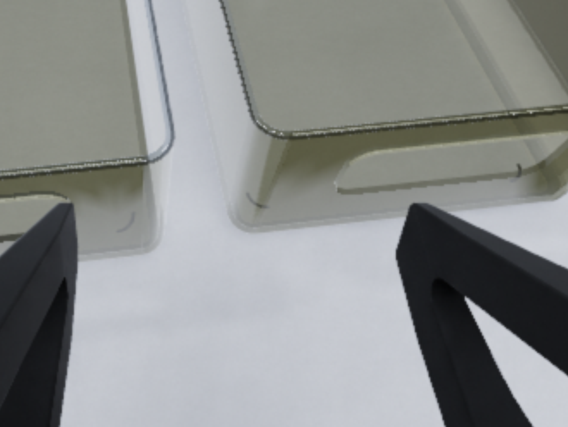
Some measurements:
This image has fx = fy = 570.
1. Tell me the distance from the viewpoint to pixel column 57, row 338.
9.4 centimetres
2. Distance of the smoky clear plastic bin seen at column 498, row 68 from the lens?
30.9 centimetres
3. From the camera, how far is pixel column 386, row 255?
25.8 centimetres
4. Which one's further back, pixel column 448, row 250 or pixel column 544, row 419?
pixel column 544, row 419
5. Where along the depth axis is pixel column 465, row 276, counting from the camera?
10.2 centimetres
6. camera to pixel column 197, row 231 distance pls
24.4 centimetres
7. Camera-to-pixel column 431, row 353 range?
11.4 centimetres
